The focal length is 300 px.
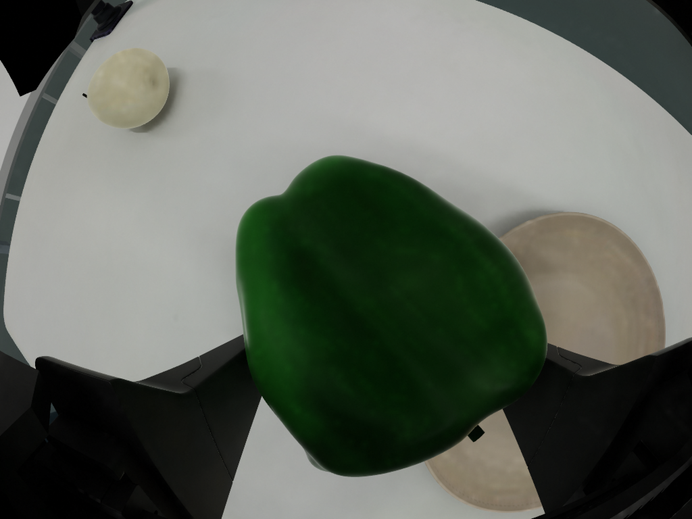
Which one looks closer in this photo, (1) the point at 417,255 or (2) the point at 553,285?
(1) the point at 417,255

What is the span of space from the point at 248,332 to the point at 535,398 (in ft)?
0.267

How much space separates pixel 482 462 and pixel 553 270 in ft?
0.483

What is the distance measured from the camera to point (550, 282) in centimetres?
17.1

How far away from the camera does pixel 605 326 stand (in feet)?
0.533

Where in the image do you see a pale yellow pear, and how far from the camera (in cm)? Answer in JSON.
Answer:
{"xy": [119, 100], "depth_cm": 16.3}

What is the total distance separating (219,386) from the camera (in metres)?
0.065

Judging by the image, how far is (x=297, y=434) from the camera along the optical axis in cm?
6.1

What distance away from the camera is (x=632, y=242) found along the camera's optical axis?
140 mm

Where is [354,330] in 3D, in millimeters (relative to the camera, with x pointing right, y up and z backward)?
(2, -15, -62)

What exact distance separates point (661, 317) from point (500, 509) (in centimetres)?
19.0

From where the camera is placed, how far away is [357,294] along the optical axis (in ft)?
0.211

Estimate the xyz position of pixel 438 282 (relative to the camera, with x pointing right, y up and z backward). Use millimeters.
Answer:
(19, -5, -60)

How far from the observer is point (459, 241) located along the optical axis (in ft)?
0.204

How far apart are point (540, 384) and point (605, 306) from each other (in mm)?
174

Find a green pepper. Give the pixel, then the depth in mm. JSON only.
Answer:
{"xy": [444, 317], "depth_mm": 58}

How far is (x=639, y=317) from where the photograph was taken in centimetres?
15.2

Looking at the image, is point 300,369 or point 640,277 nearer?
point 300,369

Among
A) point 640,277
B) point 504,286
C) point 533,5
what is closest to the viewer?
point 504,286
